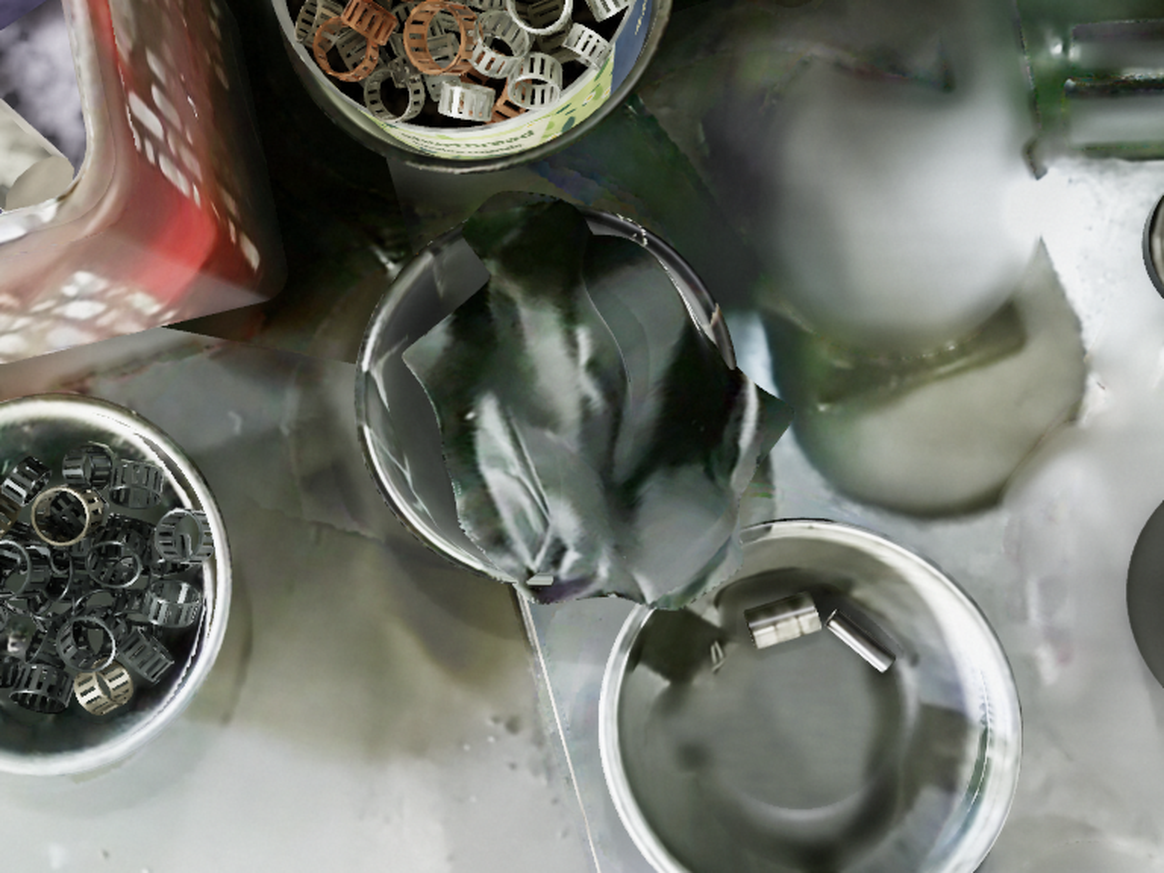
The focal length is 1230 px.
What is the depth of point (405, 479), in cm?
70.6
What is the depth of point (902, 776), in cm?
70.8
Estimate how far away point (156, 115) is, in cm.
54.8
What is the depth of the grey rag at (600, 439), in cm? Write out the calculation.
Physical span ≈ 20.3 cm
Endpoints: (471, 295), (726, 580)
Span in the image = √((726 − 471)² + (580 − 295)²) = 382 px
Depth = focal length × physical span / span in the image = 1230 × 20.3 / 382 = 65.4 cm
